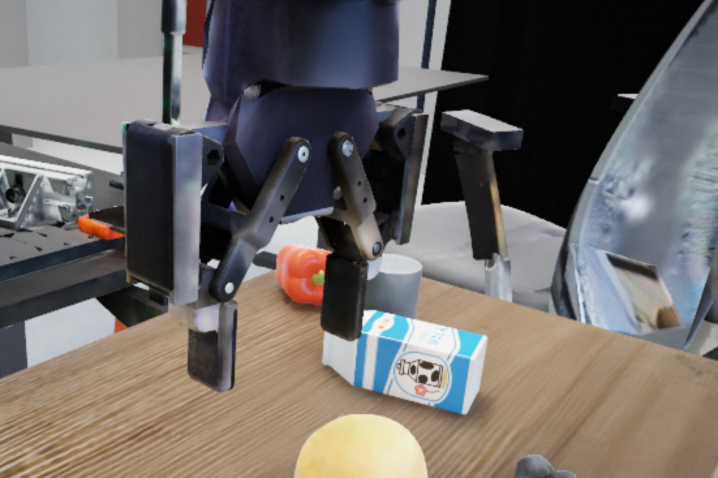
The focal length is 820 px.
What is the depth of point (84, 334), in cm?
220.4
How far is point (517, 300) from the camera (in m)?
1.20
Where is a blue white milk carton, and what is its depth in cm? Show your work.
Location: (405, 366)
Edges: (323, 340), (480, 376)
Size in the image = √((480 − 323)² + (376 − 340)²) = 161 px
Real size ≈ 10.8 cm
Distance from the camera = focal length × real size / size in the image = 820 × 10.8 / 161 = 55.0 cm
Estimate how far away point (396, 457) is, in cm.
35.2
